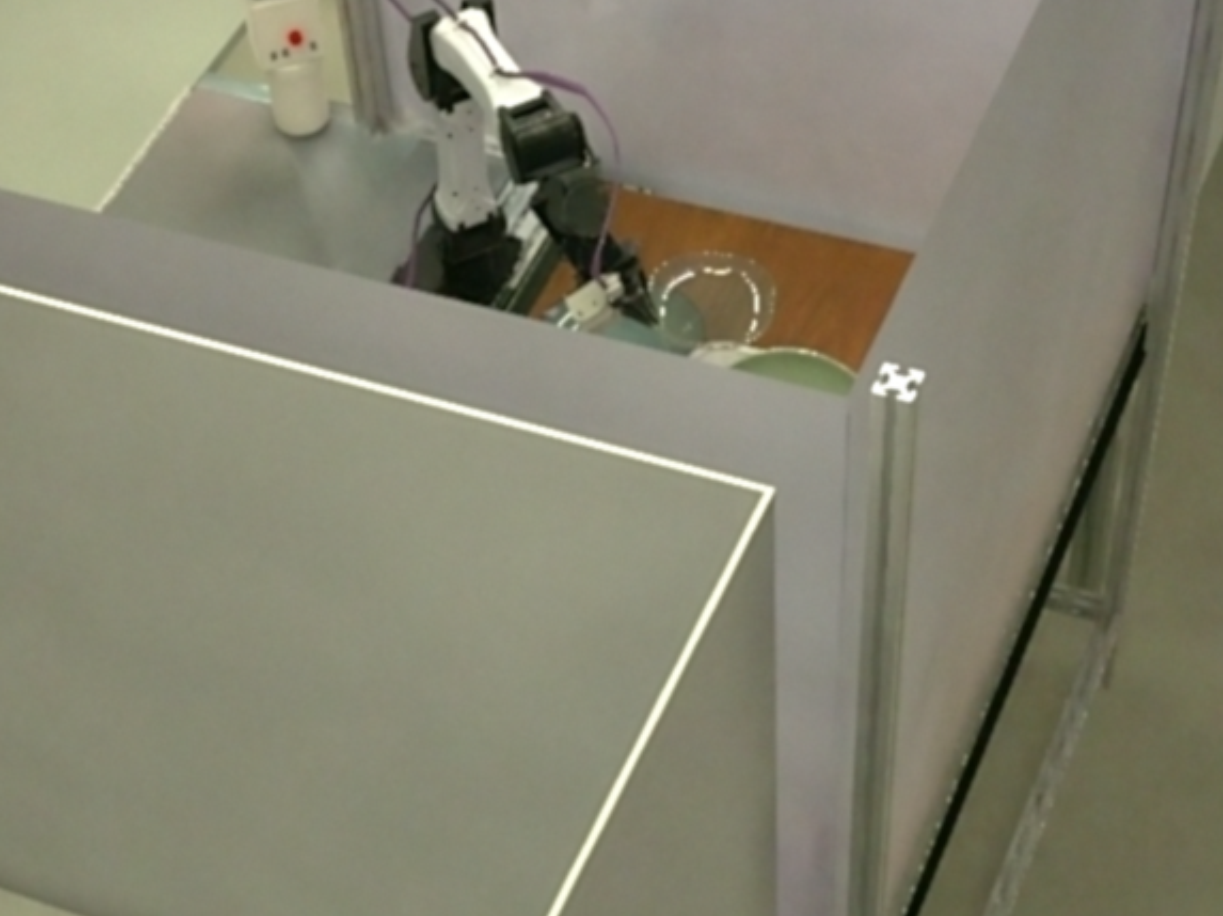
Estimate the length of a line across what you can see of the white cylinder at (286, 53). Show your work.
Physical size ≈ 9.4 cm
Edges: (256, 59), (326, 47)
Size in pixels = √((326 − 256)² + (59 − 47)²) = 71 px
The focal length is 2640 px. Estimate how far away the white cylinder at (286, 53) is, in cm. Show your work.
Depth = focal length × physical size ÷ size in pixels = 2640 × 9.4 ÷ 71 = 349.5 cm
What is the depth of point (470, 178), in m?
3.154
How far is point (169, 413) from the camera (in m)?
2.070
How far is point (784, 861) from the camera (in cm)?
240.7
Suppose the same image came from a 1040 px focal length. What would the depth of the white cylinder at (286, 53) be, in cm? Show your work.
Depth = focal length × physical size ÷ size in pixels = 1040 × 9.4 ÷ 71 = 137.7 cm
